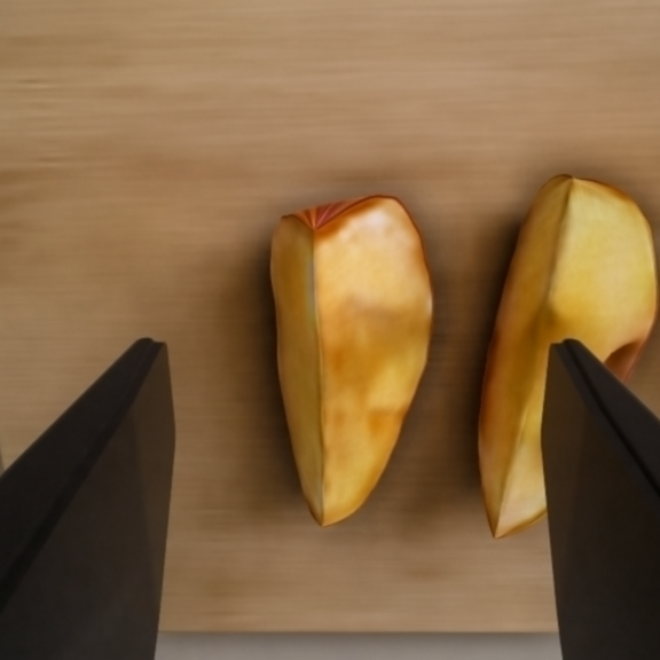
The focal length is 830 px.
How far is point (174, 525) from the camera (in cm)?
16.7
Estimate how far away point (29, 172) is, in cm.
14.0
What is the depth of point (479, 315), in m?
0.148
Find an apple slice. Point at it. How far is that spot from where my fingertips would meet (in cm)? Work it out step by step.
Where the fingertips would meet: at (358, 392), depth ≈ 8.5 cm
Apple slice: at (369, 353), depth ≈ 13.8 cm
Forward = object depth − fingertip depth = 13.8 − 8.5 = 5.3 cm
Right of the fingertips ≈ 0.2 cm
Down from the fingertips ≈ -0.2 cm
Straight-line distance = √(forward² + right² + down²) = √(5.3² + 0.2² + (-0.2)²) = 5.3 cm
